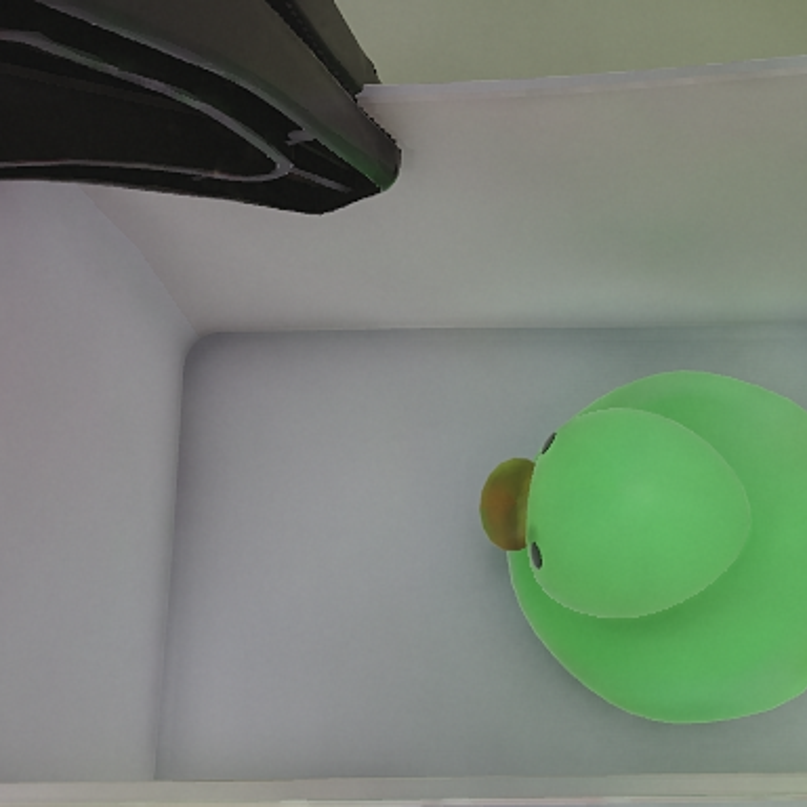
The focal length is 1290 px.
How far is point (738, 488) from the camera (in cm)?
15.5
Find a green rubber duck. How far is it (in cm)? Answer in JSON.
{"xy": [669, 488], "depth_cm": 14.7}
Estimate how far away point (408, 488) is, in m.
0.202
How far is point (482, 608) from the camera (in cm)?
19.5
